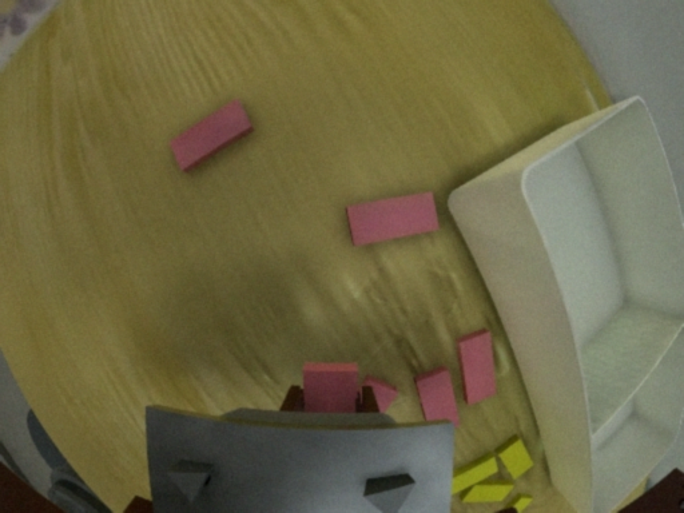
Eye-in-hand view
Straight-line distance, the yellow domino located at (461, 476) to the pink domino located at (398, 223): 18.3 cm.
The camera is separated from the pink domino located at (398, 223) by 14.7 cm.
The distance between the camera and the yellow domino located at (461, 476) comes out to 16.2 cm.
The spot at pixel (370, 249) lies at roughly 15.5 cm from the camera.
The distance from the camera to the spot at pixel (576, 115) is 15.3 cm.
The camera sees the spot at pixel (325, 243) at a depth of 15.4 cm.
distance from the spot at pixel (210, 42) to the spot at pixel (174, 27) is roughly 3.8 cm
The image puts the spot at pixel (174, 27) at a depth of 13.9 cm.
